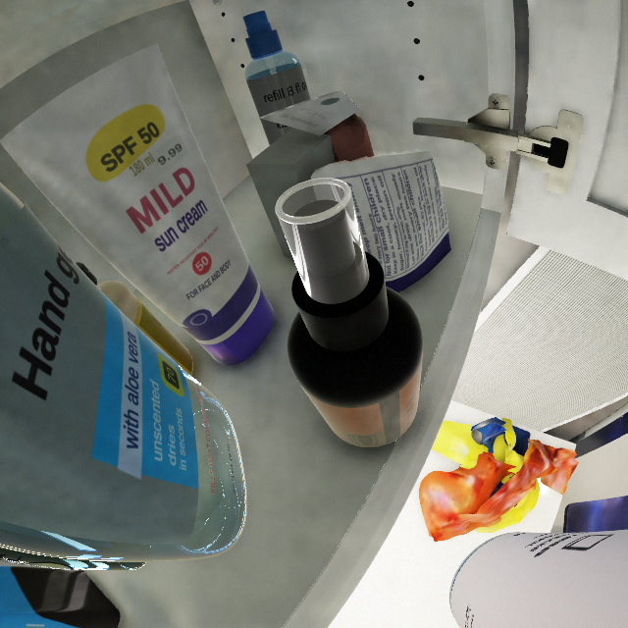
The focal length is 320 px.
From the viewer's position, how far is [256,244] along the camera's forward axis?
27.5 cm

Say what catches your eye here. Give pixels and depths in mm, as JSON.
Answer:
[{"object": "red plastic bag", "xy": [451, 497], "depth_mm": 502}, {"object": "yellow plastic bag", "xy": [450, 435], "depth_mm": 587}]

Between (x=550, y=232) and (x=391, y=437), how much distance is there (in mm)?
209

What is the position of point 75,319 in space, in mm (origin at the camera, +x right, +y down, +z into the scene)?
(-69, 2, 73)

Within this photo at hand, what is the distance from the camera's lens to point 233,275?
0.165 m

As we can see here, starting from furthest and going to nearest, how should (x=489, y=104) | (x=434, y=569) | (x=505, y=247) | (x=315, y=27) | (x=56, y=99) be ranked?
(x=434, y=569)
(x=505, y=247)
(x=315, y=27)
(x=489, y=104)
(x=56, y=99)

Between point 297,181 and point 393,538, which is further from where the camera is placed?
point 393,538

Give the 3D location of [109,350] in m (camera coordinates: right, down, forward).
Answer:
(-0.064, 0.012, 0.085)

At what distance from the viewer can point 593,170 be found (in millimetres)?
141

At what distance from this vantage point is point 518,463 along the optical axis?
0.505m

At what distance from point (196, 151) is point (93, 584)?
272mm

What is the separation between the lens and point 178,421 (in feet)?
0.361

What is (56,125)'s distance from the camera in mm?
75

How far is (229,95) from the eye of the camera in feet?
0.966

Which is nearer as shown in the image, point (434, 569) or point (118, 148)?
point (118, 148)

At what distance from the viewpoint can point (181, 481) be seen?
0.095 m

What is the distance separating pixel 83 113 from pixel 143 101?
1.08 inches

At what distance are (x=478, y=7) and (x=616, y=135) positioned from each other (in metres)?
0.127
